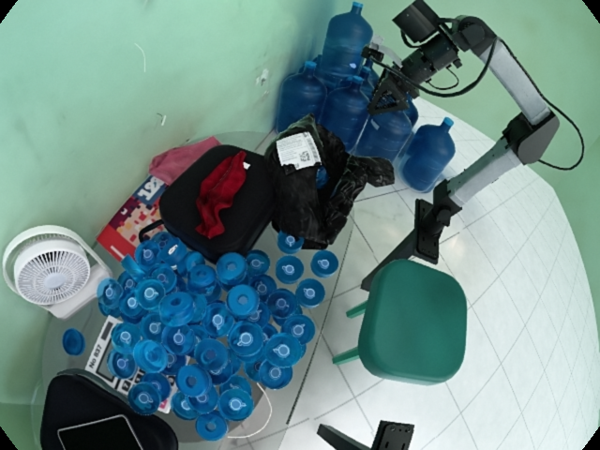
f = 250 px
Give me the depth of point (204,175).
Roughly 50.1 cm
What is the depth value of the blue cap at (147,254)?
Roughly 43.3 cm
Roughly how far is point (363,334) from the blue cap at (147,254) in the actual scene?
Roughly 49.1 cm
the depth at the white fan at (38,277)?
Roughly 23.6 cm
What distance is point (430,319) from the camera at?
Roughly 52.0 cm
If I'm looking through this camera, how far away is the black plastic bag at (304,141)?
Roughly 53.8 cm
